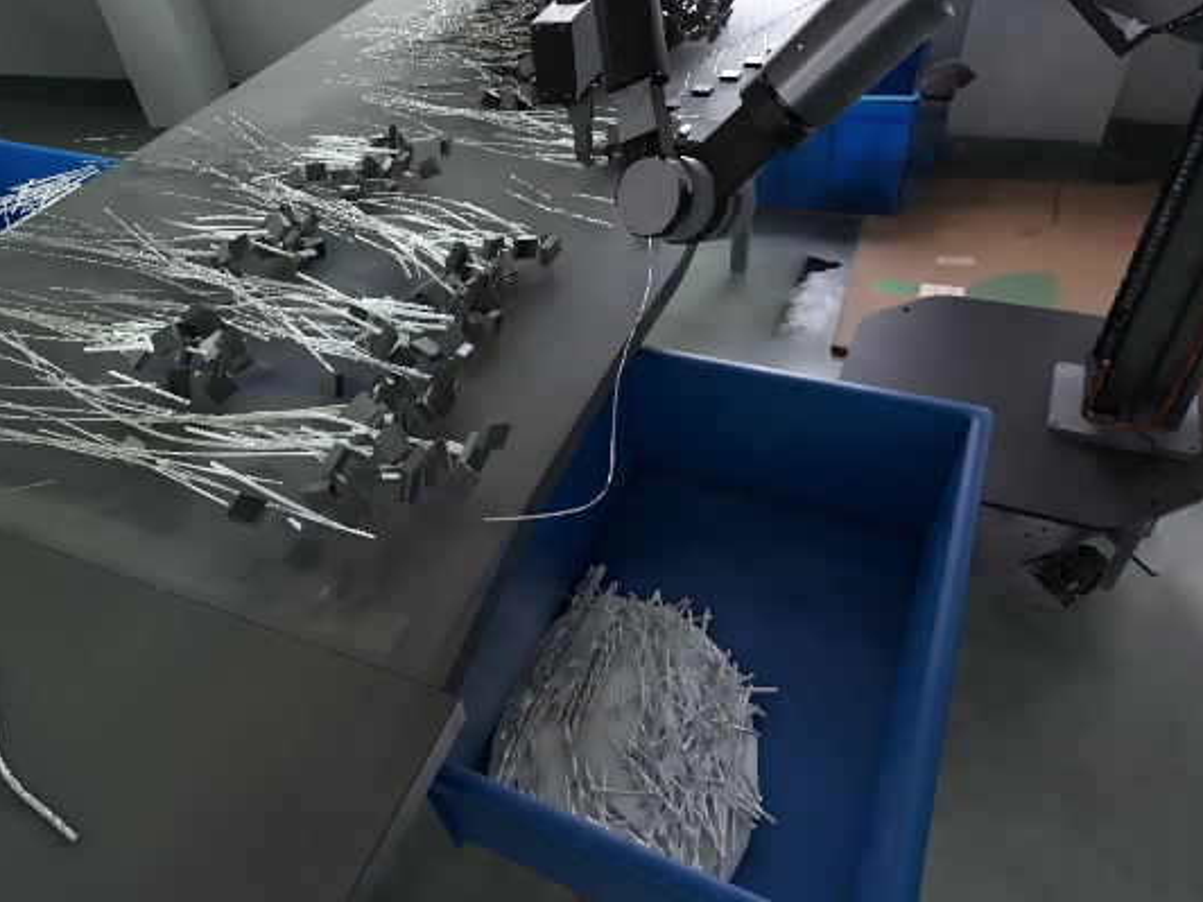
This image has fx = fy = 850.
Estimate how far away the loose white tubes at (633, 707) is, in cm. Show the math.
Actual span ~ 23.8 cm
Edges: (529, 662), (757, 762)
Apparent span = sqrt((757 - 529)**2 + (762 - 662)**2) = 249 px
Depth = focal length * actual span / apparent span = 850 * 23.8 / 249 = 81.2 cm
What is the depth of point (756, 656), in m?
0.877
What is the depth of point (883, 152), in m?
2.286
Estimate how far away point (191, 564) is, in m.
0.739
